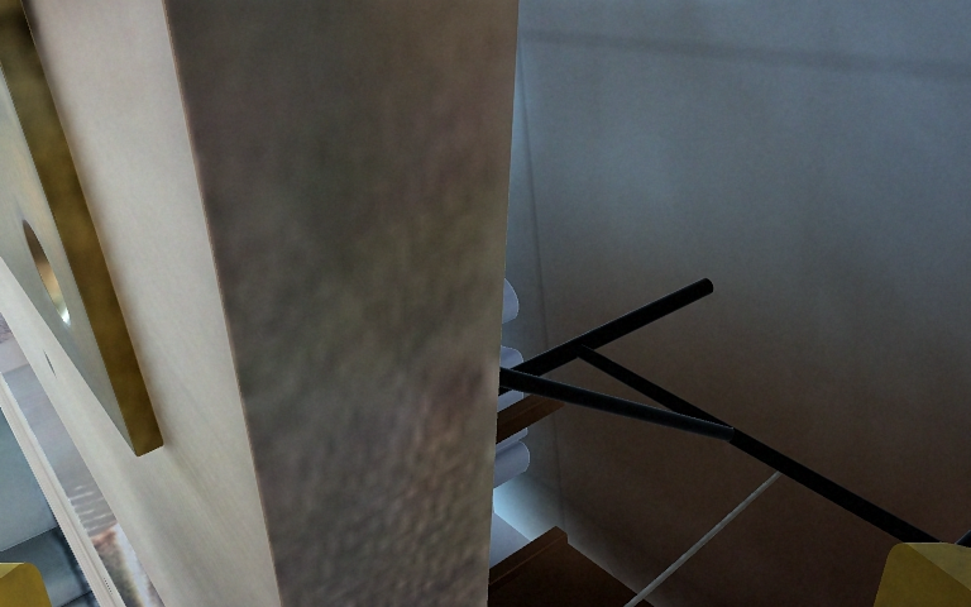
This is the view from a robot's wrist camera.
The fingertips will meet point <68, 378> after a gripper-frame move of 2.0 inches to the left, 0.4 inches up and 1.0 inches forward.
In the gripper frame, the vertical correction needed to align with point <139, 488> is 0.4 inches up.
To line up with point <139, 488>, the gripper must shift left.
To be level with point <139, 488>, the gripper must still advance 0.2 inches.
